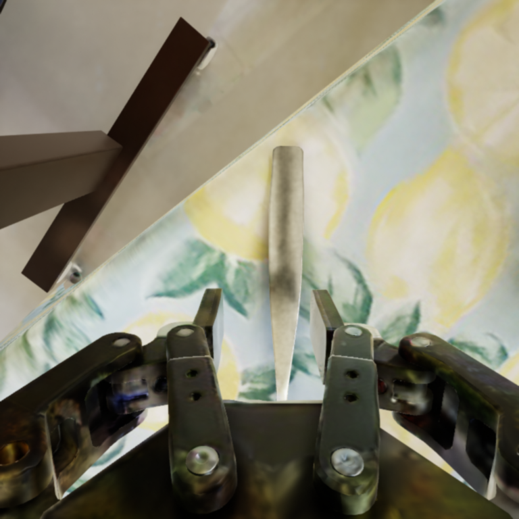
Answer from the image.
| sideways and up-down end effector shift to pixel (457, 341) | Right 99 millimetres / down 32 millimetres. |
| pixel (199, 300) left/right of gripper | Left. |
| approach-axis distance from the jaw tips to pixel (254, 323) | 33 millimetres. |
